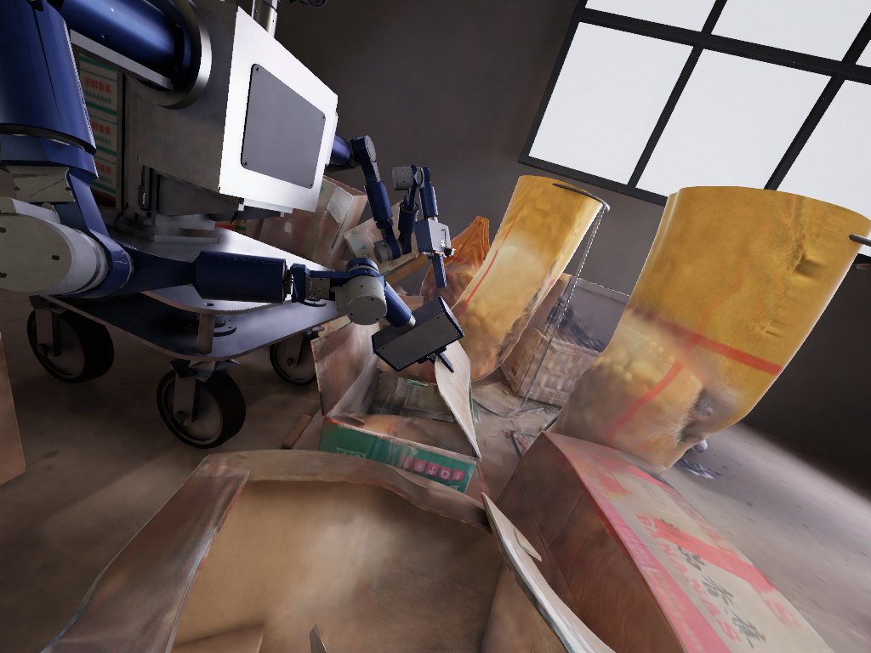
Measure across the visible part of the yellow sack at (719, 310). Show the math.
Physical span ~ 57.0 cm
Edges: (644, 460), (780, 191)
Apparent span = sqrt((780 - 644)**2 + (460 - 191)**2) = 301 px
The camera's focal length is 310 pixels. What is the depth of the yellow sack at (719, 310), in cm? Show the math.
Depth = focal length * physical span / apparent span = 310 * 57.0 / 301 = 58.7 cm
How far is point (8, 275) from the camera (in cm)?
23.9
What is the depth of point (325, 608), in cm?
40.7
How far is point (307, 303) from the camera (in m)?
0.831
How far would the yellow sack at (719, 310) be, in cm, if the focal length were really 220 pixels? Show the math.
Depth = focal length * physical span / apparent span = 220 * 57.0 / 301 = 41.7 cm
